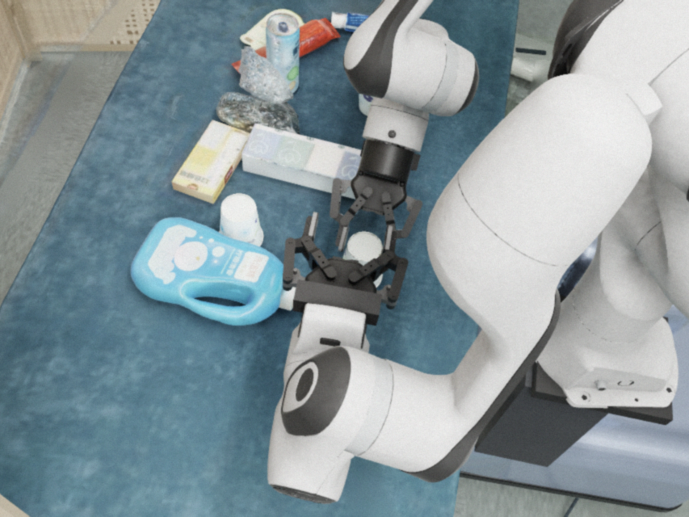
3D dist the blue detergent bottle seen at <181, 252> to the yellow small box seen at <191, 177>: 17.8 cm.
3D dist the red shiny package seen at <317, 28> to the dark plastic bag seen at <275, 115>: 23.6 cm.
the long tissue box seen at <296, 165> range from camera: 120.5 cm.
